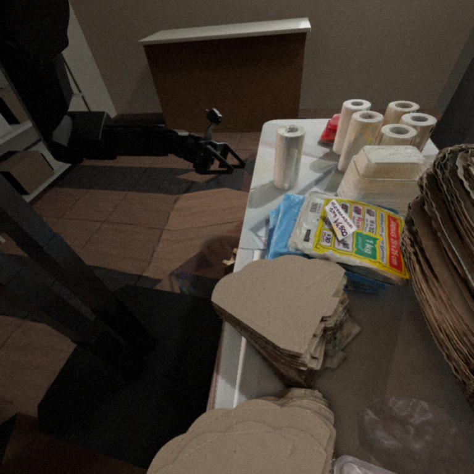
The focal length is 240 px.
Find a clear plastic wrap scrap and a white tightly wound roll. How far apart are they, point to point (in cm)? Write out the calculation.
Clear plastic wrap scrap: at (416, 426), depth: about 39.8 cm
White tightly wound roll: at (291, 148), depth: about 77.1 cm
Gap in the image plane: about 61.3 cm
Depth gap = 77.1 - 39.8 = 37.3 cm
Distance = sqrt(gap in the image plane^2 + depth gap^2) = sqrt(61.3^2 + 37.3^2) = 71.8 cm
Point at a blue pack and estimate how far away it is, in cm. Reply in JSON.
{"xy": [287, 227], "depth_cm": 62.5}
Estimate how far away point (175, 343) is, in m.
1.009
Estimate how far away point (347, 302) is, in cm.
52.5
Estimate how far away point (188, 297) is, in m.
1.151
